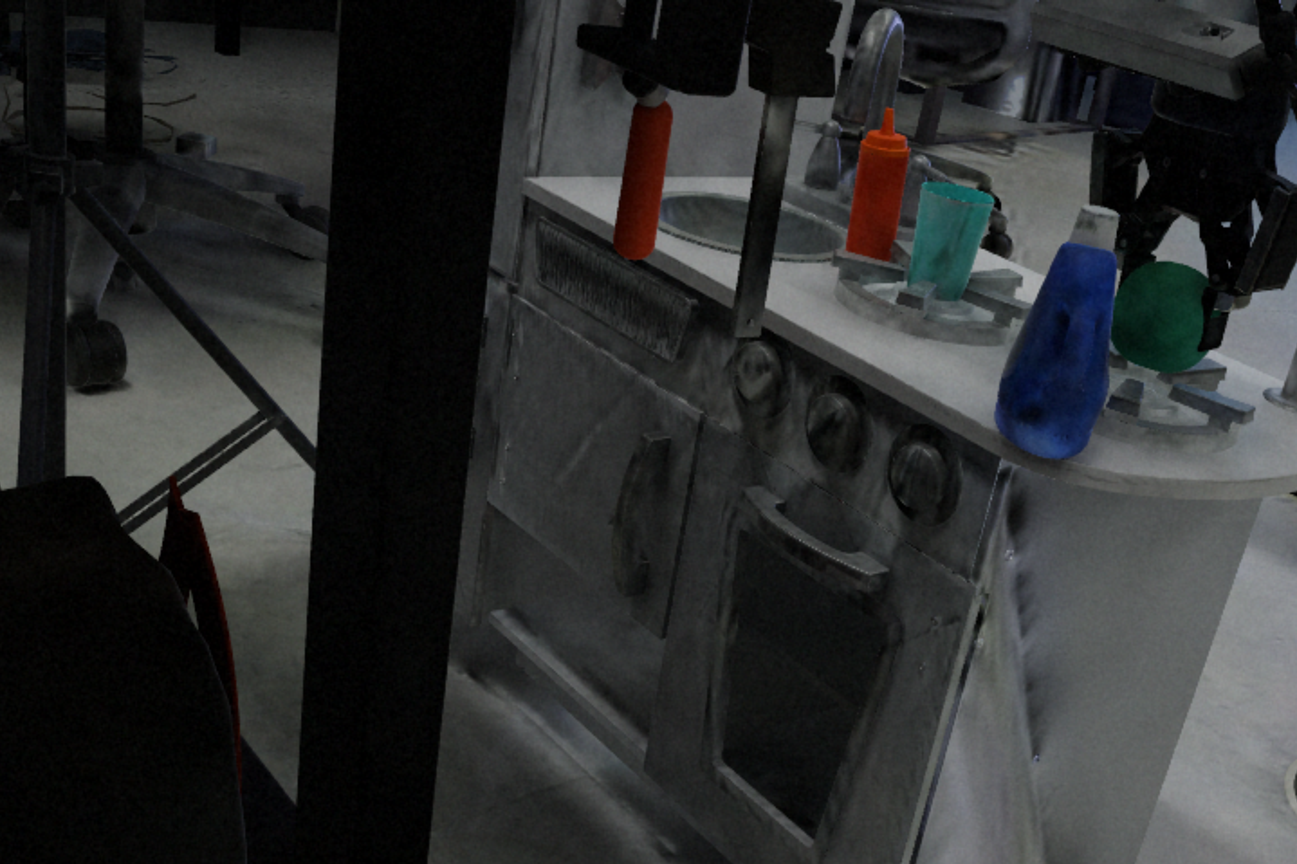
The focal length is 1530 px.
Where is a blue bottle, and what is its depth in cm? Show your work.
Location: (1077, 316)
Edges: (1031, 452), (1099, 249)
Span in pixels = √((1099 - 1031)² + (452 - 249)²) = 214 px
True span ≈ 11.0 cm
Distance = focal length · true span / span in pixels = 1530 · 11.0 / 214 = 78.6 cm
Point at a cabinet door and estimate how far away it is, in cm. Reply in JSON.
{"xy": [588, 448], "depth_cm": 112.6}
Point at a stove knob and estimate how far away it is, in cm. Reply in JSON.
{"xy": [924, 480], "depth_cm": 86.9}
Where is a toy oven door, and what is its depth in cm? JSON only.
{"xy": [744, 735], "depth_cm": 105.6}
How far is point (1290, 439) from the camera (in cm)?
91.8
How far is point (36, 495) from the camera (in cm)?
62.3
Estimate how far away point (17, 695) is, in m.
0.538
